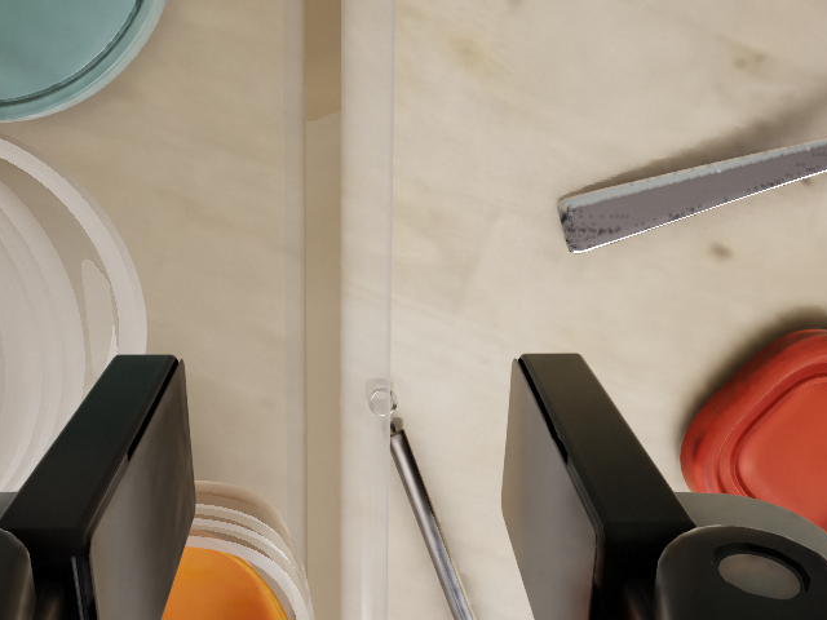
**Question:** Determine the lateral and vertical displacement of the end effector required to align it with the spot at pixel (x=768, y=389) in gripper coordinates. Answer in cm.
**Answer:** right 12.2 and down 5.3

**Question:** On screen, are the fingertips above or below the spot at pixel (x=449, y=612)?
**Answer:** above

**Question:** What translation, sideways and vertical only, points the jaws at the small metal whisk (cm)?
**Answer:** right 1.5 and down 7.5

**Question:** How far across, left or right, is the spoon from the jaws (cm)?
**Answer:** right 7.0

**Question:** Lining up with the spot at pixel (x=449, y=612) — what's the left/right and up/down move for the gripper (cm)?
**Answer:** right 3.2 and down 13.1

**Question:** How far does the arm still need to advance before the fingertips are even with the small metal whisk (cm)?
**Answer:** 13.1

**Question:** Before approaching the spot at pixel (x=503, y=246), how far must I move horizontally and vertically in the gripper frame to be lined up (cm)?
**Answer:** right 4.6 and down 1.5

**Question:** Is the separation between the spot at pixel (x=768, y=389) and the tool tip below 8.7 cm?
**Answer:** no

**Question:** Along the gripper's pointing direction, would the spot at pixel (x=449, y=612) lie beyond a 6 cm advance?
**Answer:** yes

